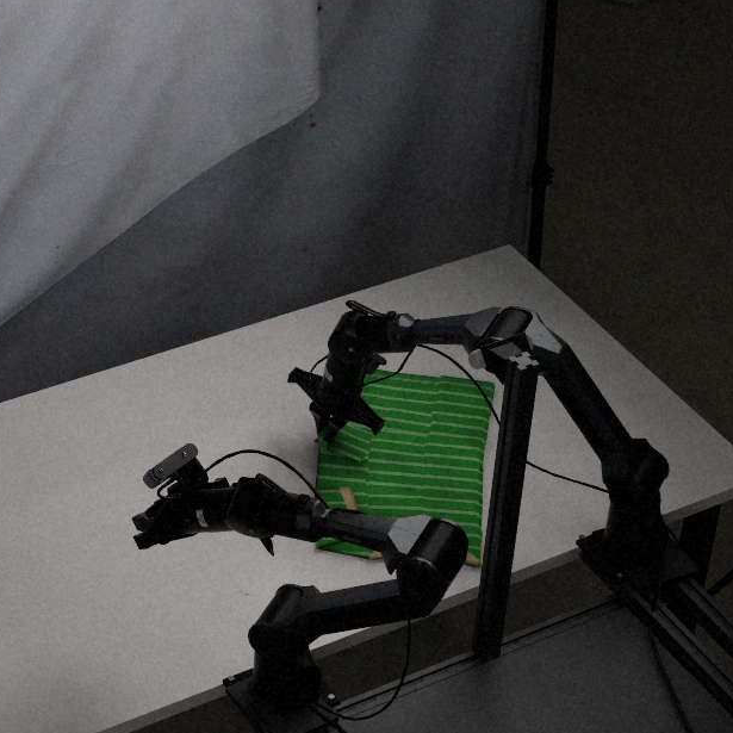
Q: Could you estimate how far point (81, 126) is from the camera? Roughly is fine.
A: Its depth is about 3.8 meters.
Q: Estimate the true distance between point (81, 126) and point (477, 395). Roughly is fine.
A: Close to 0.8 meters.
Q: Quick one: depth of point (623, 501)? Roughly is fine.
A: Looks like 3.4 meters.
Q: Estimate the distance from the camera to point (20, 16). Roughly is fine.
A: Close to 3.6 meters.
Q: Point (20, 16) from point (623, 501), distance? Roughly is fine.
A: Looks like 1.2 meters.
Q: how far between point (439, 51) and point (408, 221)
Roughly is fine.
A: It comes to 0.4 meters.
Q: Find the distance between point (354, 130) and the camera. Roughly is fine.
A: I'd estimate 4.2 meters.
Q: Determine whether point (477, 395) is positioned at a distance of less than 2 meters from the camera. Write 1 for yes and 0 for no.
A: 0
